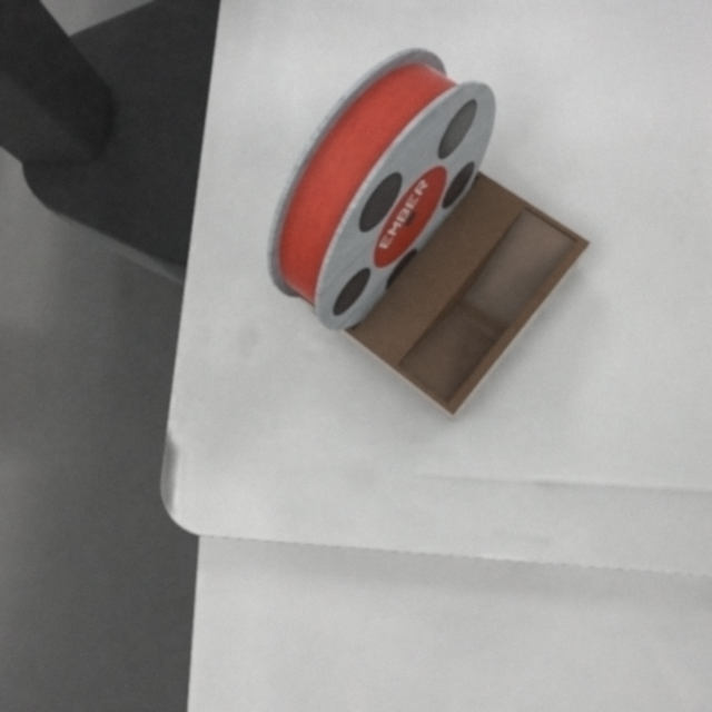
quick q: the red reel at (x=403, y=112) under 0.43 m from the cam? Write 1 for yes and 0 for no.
1
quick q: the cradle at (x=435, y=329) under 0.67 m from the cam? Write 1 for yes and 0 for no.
1
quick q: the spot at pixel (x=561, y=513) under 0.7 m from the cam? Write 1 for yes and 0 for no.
1
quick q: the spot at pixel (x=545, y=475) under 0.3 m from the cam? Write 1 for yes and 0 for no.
0
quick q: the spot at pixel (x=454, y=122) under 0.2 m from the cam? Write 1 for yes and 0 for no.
0
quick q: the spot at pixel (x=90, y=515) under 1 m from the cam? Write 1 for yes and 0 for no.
0
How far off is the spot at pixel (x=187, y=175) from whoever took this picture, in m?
1.017 m
